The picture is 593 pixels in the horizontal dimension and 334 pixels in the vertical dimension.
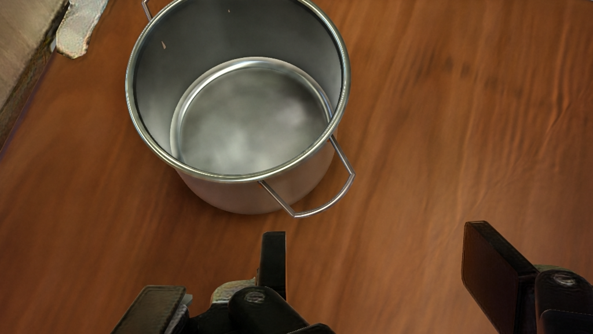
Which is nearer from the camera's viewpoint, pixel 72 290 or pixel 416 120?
pixel 72 290

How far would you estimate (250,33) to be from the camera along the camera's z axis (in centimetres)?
27.0

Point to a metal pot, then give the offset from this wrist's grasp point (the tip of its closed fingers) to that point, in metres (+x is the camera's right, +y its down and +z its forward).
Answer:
(243, 126), offset (-0.054, -0.049, 0.113)

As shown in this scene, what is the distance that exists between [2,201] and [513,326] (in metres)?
0.26

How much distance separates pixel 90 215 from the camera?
27.2 centimetres

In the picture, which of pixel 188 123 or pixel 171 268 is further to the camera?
pixel 188 123

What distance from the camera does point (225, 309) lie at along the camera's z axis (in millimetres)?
124

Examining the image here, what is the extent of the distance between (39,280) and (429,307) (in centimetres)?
19.5

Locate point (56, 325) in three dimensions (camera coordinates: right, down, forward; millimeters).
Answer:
(-118, 78, 254)

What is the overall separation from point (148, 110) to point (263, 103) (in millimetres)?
71

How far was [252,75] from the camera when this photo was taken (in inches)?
11.59

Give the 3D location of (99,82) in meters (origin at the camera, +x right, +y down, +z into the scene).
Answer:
(-0.113, -0.049, 0.298)

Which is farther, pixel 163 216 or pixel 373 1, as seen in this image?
pixel 373 1

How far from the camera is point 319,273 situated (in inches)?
10.19

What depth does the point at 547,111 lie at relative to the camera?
285 millimetres

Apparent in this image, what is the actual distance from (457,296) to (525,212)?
2.25 inches

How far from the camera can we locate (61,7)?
1.028 feet

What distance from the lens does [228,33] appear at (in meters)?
0.27
